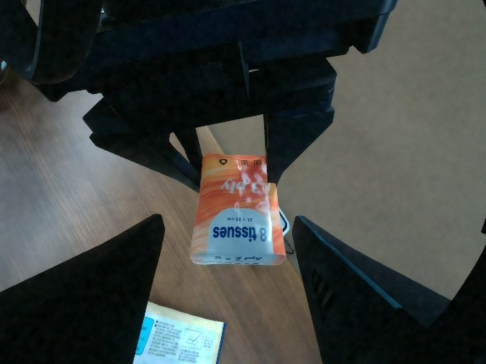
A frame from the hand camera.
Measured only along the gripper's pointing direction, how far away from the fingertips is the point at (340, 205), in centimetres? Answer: 23.0 cm.
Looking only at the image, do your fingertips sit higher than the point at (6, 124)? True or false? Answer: False.
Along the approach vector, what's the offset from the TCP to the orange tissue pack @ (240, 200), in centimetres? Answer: 1.0 cm.
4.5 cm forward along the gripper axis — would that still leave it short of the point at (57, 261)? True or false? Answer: True.
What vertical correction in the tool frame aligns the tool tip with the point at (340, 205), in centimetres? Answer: 17.4 cm down.
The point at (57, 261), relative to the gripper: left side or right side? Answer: Left.
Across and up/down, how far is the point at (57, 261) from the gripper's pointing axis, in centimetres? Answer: 21.5 cm to the left and 12.0 cm down.
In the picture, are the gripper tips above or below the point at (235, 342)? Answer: Above.
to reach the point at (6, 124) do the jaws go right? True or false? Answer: False.
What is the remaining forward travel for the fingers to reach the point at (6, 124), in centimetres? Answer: 18.1 cm.
